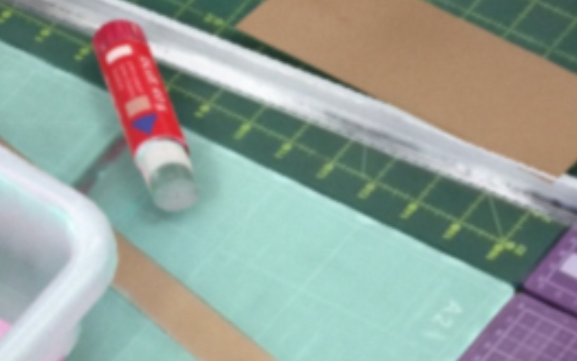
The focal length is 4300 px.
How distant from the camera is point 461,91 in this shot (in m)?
2.195

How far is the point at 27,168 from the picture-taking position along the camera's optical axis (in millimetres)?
2066

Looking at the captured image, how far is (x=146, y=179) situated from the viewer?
2.148 m

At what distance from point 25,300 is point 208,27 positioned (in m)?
0.214

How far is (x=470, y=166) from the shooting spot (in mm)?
2168

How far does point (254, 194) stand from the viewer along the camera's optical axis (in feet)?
7.095

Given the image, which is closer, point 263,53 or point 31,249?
point 31,249

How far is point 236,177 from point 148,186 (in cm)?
5.0

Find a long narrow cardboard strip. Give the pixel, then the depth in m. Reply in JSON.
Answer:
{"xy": [181, 322], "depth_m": 2.104}

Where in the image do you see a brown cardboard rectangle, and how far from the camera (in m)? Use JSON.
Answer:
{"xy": [401, 40], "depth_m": 2.224}

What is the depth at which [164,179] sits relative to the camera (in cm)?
213.6

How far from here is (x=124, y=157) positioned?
2183 millimetres

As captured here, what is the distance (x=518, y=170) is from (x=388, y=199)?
0.067 metres

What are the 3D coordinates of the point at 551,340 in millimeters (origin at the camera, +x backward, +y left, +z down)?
(-2092, -128, 78)

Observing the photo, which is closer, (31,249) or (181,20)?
(31,249)

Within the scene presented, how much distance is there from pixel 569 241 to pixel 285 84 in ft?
0.582

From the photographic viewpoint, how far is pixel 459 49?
7.283ft

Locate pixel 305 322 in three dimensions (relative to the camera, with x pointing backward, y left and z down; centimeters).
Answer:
(-210.4, -0.8, 7.0)
